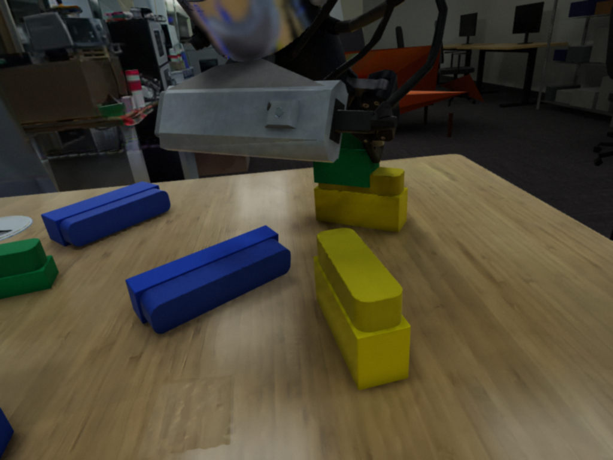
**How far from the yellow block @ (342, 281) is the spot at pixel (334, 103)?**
The 3D distance between the spot at pixel (334, 103) and the yellow block @ (342, 281) comes to 9.9 centimetres.

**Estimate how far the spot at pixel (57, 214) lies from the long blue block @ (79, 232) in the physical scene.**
The actual distance between the long blue block @ (79, 232) and the spot at pixel (57, 214) is close to 4.3 centimetres.

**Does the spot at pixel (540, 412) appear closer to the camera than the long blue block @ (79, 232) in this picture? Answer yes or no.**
yes

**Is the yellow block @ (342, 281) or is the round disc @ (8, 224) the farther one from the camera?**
Of the pair the yellow block @ (342, 281) and the round disc @ (8, 224), the one farther out is the round disc.

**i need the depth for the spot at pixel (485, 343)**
The z-distance from the camera to the spot at pixel (485, 343) is 25.3 centimetres.

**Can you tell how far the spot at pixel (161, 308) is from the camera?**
The z-distance from the camera to the spot at pixel (161, 308) is 27.6 centimetres.

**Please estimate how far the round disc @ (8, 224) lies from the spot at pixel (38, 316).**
Measured point to point, the round disc @ (8, 224) and the spot at pixel (38, 316) are 26.0 centimetres apart.

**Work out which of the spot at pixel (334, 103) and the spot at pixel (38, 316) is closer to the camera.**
Measured from the camera, the closer of the spot at pixel (334, 103) and the spot at pixel (38, 316) is the spot at pixel (334, 103).

